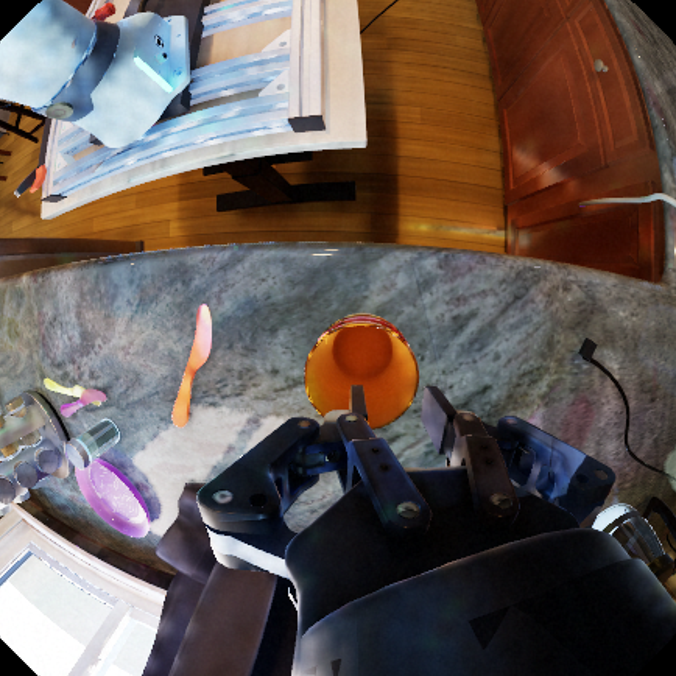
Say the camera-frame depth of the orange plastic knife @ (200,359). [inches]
13.4 inches.
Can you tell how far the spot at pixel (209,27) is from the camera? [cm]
26.5 centimetres.
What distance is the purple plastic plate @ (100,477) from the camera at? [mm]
418 millimetres.
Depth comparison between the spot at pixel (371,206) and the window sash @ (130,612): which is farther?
The spot at pixel (371,206).
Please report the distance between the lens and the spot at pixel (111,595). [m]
0.387 metres.
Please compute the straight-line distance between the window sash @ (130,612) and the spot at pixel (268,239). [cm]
129.5 centimetres.
